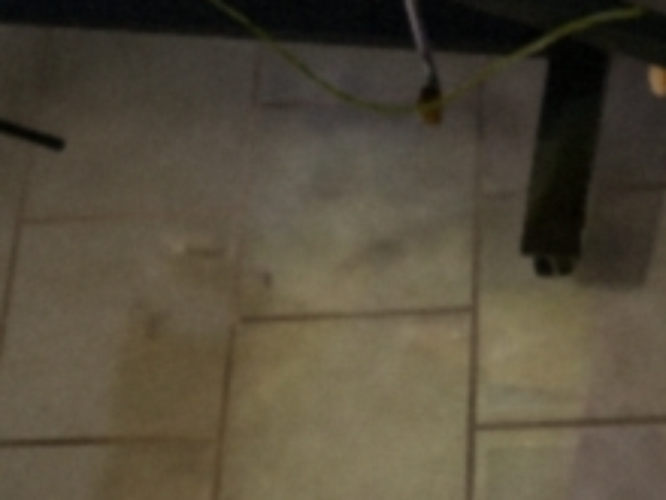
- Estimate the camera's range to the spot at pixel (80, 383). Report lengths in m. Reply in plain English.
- I'd estimate 2.19 m.
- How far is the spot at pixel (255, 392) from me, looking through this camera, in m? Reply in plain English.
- Looks like 2.13 m.
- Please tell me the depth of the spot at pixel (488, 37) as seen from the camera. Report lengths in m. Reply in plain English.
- 2.10 m.
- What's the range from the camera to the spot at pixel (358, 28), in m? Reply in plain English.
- That's 2.15 m.
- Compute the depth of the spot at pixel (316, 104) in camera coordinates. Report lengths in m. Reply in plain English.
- 2.29 m.
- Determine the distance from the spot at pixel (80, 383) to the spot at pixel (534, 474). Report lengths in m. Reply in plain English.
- About 0.60 m apart.
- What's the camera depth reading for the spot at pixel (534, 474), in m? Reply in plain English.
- It's 1.99 m away.
